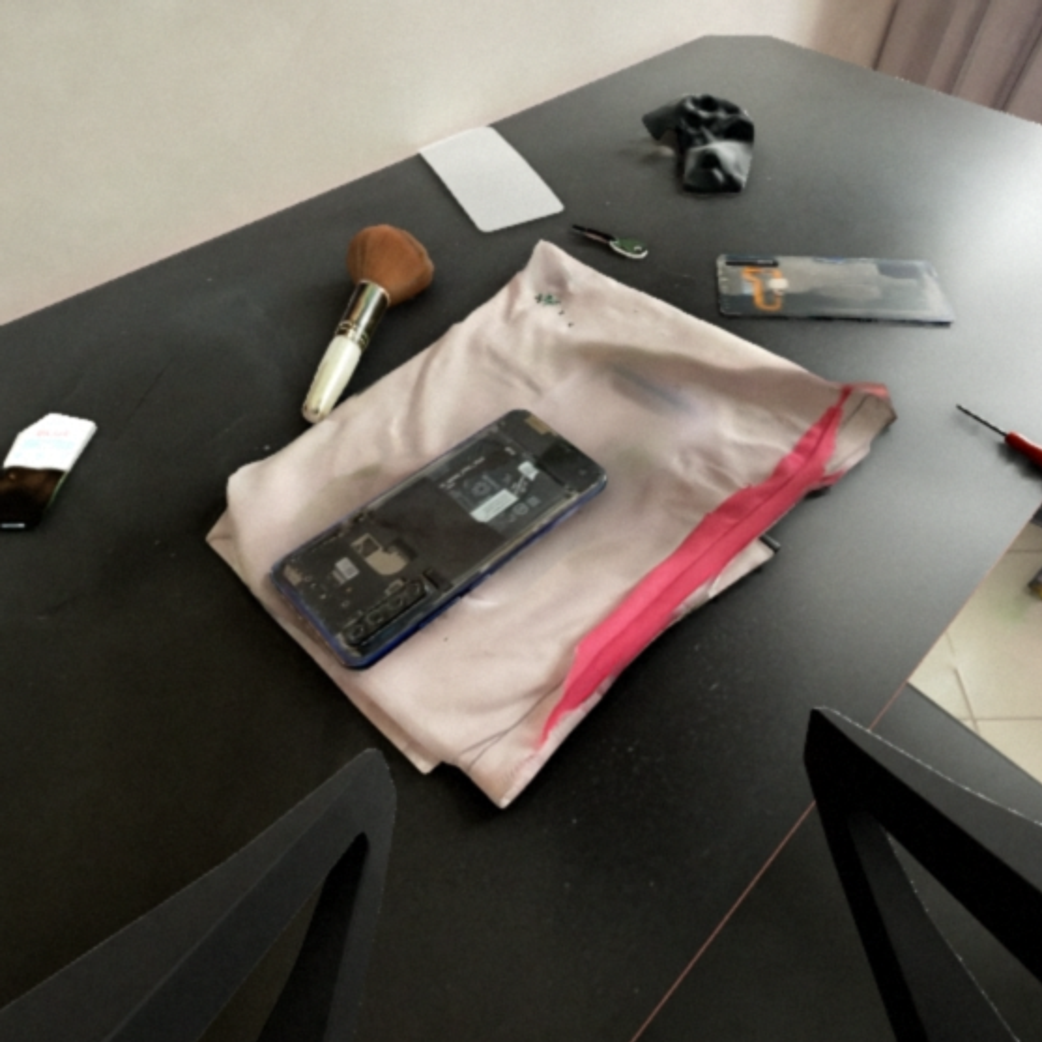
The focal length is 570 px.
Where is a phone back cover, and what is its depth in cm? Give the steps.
Pixel: (846, 290)
Opposite edges: (718, 283), (944, 292)
Size in pixels = sqrt((944 - 718)**2 + (292 - 283)**2) = 226 px
True size ~ 15.7 cm
Distance from the camera = focal length * true size / size in pixels = 570 * 15.7 / 226 = 39.6 cm
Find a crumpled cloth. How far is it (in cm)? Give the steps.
Pixel: (709, 159)
Opposite edges: (683, 158), (750, 118)
Size in pixels = sqrt((750 - 683)**2 + (158 - 118)**2) = 78 px
True size ~ 6.8 cm
Distance from the camera = focal length * true size / size in pixels = 570 * 6.8 / 78 = 49.7 cm
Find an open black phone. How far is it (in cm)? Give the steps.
Pixel: (509, 476)
Opposite edges: (308, 626), (559, 435)
Size in pixels = sqrt((559 - 308)**2 + (626 - 435)**2) = 315 px
True size ~ 15.8 cm
Distance from the camera = focal length * true size / size in pixels = 570 * 15.8 / 315 = 28.6 cm
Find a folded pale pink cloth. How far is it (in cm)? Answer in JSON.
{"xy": [668, 543], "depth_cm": 28.3}
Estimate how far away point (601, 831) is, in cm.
22.2
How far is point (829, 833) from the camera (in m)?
0.102
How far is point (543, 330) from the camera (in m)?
0.366
